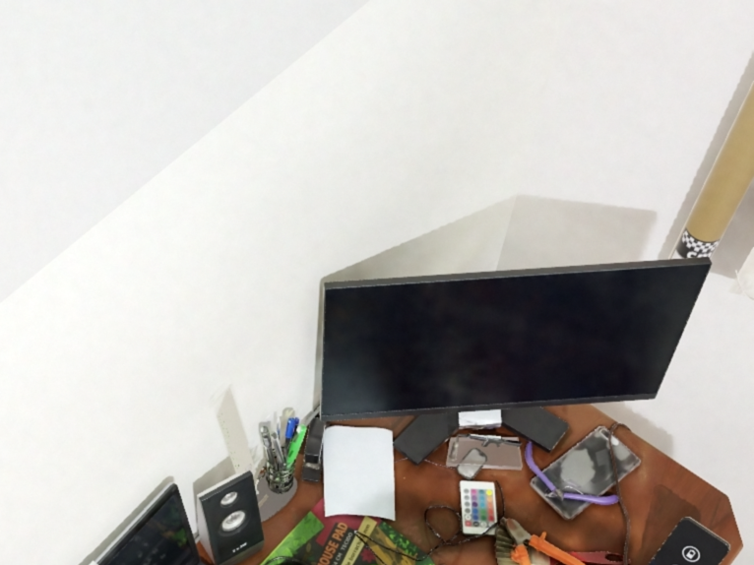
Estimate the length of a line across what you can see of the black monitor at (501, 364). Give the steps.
Real size ≈ 49.6 cm
Edges: (321, 377), (674, 353)
Size in pixels = sqrt((674 - 321)^2 + (377 - 353)^2) = 354 px
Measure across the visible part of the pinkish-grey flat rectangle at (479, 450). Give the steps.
Real size ≈ 10.9 cm
Edges: (447, 449), (520, 453)
Size in pixels = sqrt((520 - 447)^2 + (453 - 449)^2) = 73 px
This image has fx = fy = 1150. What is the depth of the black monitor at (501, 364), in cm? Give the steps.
Distance from the camera = focal length * real size / size in pixels = 1150 * 49.6 / 354 = 161.1 cm
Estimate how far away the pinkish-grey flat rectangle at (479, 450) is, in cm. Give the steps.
Distance from the camera = focal length * real size / size in pixels = 1150 * 10.9 / 73 = 171.7 cm
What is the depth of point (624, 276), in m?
1.470
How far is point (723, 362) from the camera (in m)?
1.874
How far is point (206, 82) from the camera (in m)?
1.010
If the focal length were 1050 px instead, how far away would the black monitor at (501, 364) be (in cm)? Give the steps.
Distance from the camera = focal length * real size / size in pixels = 1050 * 49.6 / 354 = 147.1 cm
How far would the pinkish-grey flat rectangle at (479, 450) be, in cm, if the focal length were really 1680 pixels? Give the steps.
Distance from the camera = focal length * real size / size in pixels = 1680 * 10.9 / 73 = 250.8 cm
